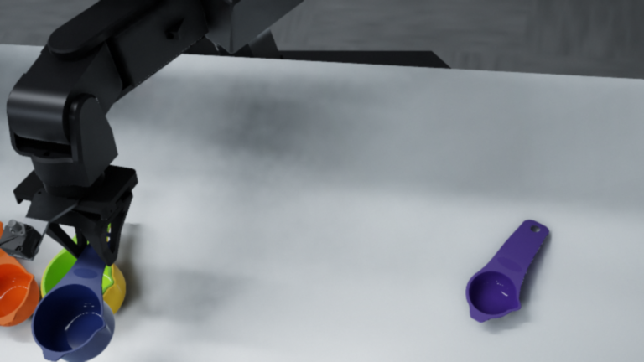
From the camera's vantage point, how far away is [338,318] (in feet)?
3.167

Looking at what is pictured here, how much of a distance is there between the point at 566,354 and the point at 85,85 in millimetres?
534

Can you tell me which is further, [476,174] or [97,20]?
[476,174]

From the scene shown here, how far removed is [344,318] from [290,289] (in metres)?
0.071

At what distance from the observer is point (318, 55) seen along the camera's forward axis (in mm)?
1750

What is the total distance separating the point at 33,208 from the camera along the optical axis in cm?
83.0

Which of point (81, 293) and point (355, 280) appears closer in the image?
point (81, 293)

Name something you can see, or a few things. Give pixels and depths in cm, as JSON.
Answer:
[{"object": "purple measuring cup", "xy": [503, 282], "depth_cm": 94.2}, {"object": "dark blue measuring cup", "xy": [64, 318], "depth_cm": 93.4}]

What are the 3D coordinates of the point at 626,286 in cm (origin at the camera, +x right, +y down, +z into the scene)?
(31.2, 10.8, 92.3)

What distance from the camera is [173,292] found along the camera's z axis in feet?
3.337

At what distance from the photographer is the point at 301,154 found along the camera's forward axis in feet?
3.515

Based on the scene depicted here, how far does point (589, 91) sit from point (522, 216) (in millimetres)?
177

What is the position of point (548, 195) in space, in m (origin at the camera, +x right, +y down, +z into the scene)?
(0.249, 0.016, 0.987)

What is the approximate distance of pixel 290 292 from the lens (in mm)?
990

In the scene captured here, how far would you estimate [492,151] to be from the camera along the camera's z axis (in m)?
1.025

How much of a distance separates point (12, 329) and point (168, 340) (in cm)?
19.0

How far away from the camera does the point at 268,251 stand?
1019 mm

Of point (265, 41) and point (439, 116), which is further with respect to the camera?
point (265, 41)
